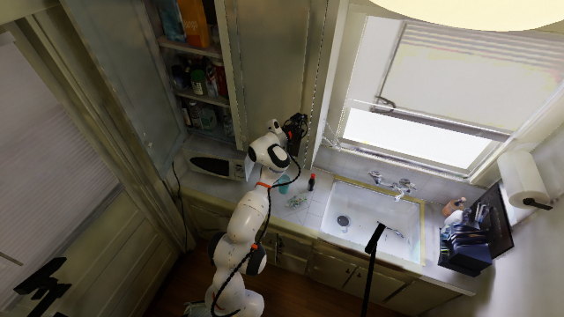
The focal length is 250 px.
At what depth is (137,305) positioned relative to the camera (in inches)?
76.54

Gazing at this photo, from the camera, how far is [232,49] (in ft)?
3.669

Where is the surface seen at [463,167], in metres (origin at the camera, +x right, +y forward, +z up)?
(1.141, 1.590, -0.058)

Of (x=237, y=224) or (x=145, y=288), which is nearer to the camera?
(x=237, y=224)

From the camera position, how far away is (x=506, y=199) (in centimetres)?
139.9

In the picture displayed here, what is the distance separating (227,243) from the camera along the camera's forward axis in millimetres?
876

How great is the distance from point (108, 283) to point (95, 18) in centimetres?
152.7

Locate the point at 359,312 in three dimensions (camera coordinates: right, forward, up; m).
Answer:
(0.642, 2.098, -1.279)

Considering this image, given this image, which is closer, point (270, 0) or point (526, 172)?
point (270, 0)

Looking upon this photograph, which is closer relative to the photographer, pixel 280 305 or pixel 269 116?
pixel 269 116

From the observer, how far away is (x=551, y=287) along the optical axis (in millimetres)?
1009

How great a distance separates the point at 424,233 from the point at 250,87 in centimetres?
142.8

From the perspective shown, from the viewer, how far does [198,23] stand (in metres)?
1.139

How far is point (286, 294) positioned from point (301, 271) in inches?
9.33

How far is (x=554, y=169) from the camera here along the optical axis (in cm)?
114.6

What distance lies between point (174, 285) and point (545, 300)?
2368mm

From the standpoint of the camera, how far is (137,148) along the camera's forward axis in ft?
4.555
